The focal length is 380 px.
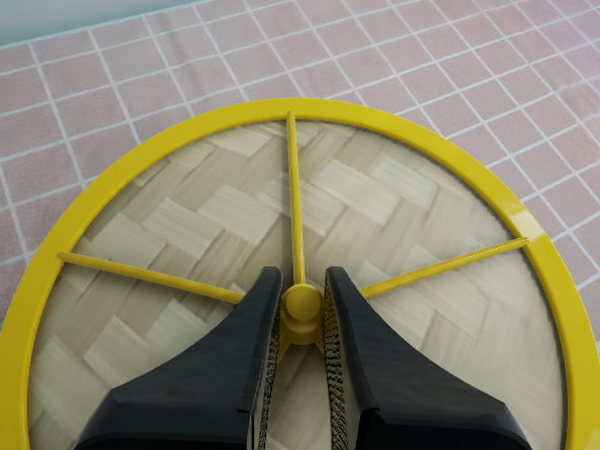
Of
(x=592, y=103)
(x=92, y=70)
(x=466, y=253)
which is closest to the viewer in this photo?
(x=466, y=253)

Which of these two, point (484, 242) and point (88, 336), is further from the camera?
point (484, 242)

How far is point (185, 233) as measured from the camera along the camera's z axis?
14.8 cm

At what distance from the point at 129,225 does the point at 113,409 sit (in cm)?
11.5

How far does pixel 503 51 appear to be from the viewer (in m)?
0.401

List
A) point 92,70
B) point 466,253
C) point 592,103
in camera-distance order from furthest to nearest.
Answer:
point 592,103 > point 92,70 > point 466,253

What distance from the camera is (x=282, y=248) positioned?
0.465 ft

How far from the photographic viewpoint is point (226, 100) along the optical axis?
32.5 centimetres

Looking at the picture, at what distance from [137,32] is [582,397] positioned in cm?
39.1

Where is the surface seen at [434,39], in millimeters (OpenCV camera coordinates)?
(135, -187, 393)

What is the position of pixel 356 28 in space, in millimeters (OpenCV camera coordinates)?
(56, -194, 383)

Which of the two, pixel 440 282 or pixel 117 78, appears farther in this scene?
pixel 117 78

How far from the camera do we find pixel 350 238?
14.5 centimetres

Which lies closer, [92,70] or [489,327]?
[489,327]

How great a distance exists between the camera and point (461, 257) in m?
0.144

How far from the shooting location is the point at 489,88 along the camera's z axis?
0.378 m

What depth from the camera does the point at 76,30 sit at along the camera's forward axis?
1.085 ft

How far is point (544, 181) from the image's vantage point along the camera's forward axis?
13.50 inches

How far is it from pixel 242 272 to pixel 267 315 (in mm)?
51

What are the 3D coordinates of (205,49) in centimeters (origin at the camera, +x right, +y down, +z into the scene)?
(-8.5, -15.6, 34.3)

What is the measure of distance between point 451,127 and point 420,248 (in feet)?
0.797

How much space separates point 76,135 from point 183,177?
18.2 centimetres

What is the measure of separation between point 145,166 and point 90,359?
0.082m
